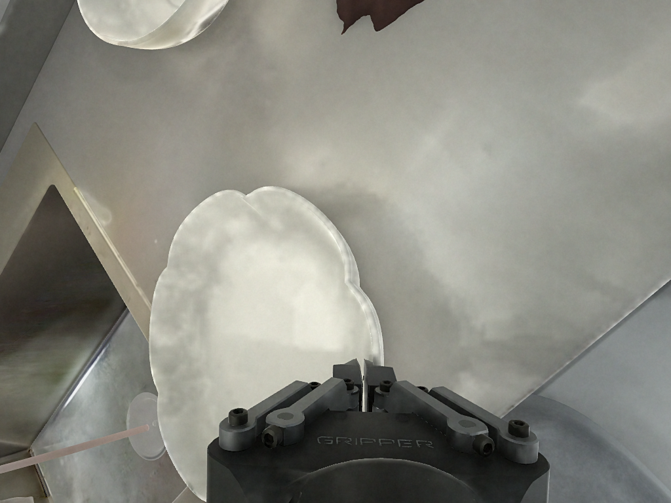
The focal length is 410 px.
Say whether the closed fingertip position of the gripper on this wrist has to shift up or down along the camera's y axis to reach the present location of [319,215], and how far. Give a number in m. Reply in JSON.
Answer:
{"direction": "up", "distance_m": 0.081}

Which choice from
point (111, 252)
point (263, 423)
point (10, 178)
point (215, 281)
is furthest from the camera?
point (10, 178)

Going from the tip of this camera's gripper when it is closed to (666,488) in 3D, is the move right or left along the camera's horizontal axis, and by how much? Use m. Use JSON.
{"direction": "right", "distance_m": 0.587}

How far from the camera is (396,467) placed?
8.2 cm

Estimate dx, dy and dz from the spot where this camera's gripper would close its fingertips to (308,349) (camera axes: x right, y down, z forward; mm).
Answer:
(-31, 3, 41)

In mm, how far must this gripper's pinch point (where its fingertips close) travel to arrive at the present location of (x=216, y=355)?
145

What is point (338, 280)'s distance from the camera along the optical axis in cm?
25.4

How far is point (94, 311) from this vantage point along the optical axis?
0.650 m

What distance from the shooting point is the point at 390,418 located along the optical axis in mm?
131

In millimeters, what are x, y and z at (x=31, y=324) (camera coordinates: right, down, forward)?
(-439, 106, 588)

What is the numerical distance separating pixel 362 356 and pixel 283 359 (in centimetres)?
6.9

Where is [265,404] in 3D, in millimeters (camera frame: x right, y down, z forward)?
(-22, 47, 124)

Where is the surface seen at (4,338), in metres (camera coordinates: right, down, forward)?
(-0.468, 0.124, 0.576)

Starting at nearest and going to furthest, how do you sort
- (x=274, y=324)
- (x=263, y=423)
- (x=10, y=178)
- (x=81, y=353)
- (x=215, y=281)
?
1. (x=263, y=423)
2. (x=274, y=324)
3. (x=215, y=281)
4. (x=10, y=178)
5. (x=81, y=353)

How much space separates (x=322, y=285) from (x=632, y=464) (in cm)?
74.5

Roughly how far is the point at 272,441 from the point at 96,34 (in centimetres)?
38.2

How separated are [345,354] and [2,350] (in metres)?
0.597

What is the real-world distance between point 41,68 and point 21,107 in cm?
5.6

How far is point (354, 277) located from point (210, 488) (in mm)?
129

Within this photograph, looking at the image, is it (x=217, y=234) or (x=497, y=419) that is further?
(x=217, y=234)

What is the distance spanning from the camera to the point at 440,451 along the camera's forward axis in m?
0.112

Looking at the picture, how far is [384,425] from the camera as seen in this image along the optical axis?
12.7cm

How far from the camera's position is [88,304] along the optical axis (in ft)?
2.073

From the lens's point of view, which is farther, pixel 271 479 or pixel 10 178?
pixel 10 178

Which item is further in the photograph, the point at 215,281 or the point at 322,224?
the point at 215,281

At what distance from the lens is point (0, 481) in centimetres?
74.1

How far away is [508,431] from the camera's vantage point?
11.1 cm
